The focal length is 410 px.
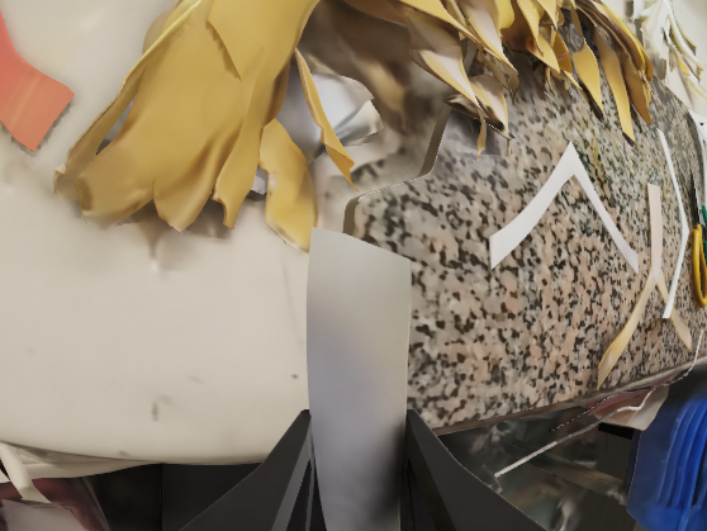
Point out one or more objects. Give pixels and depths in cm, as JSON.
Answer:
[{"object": "curled strips", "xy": [659, 12], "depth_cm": 37.8}, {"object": "pale grey strip", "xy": [365, 322], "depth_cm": 11.0}]

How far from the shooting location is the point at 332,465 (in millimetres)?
110

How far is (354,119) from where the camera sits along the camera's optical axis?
0.692 feet

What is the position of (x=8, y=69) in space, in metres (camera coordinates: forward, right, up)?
(0.136, -0.170, 0.094)

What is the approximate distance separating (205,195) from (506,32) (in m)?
0.24

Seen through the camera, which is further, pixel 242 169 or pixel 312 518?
pixel 312 518

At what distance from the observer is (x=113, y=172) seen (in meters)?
0.15

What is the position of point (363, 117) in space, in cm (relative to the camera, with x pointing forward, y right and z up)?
(21.2, 0.5, 7.9)

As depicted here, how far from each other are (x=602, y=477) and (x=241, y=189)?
1.11 meters

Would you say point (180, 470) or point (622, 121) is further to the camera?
point (180, 470)

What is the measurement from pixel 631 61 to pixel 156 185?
397 millimetres

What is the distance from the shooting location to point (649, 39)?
368mm

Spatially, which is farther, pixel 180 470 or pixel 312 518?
pixel 312 518

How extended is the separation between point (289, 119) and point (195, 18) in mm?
71

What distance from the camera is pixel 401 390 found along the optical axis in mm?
110

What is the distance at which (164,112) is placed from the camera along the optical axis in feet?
0.48

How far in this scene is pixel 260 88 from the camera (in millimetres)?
172

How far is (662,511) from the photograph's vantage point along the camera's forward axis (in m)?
0.60
